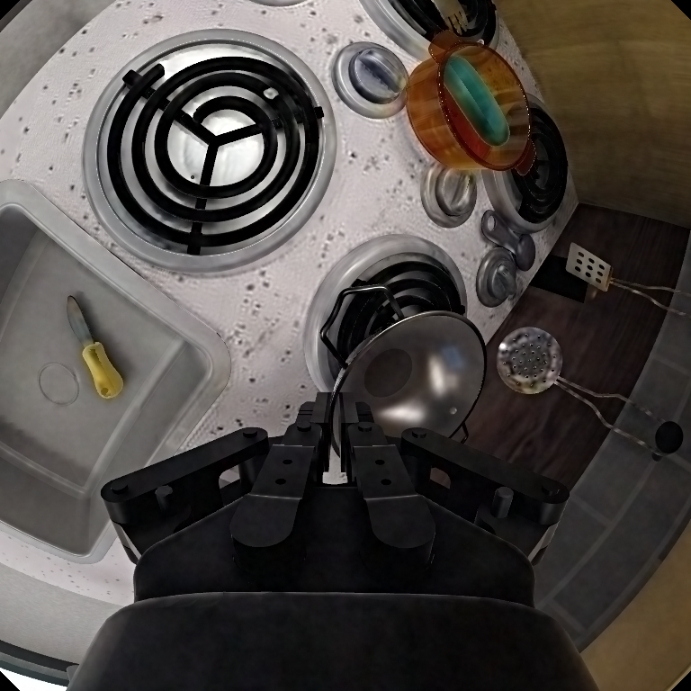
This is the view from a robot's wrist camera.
How far into the scene is pixel (x=419, y=390), counting from the camera (inches)? A rough figure will do. Answer in JSON.
=> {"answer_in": 8}
Is the gap between the camera and the stove knob near (x=376, y=78) smaller than 3 in? Answer in JSON.
=> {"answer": false}
In this image, is the skimmer ladle near (x=519, y=337) over 6 in away from the camera? Answer in JSON.
=> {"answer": true}
I wonder if pixel (x=380, y=74) is further away from the camera than the slotted spatula near (x=572, y=263). Answer in JSON.
=> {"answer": false}
Depth of pixel (x=266, y=296) from the viewer (inches)? A rough figure will do. Answer in JSON.
=> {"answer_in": 7}
Pick the farther one: pixel (x=480, y=4) or pixel (x=313, y=505). Answer in JSON.
=> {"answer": "pixel (x=480, y=4)"}
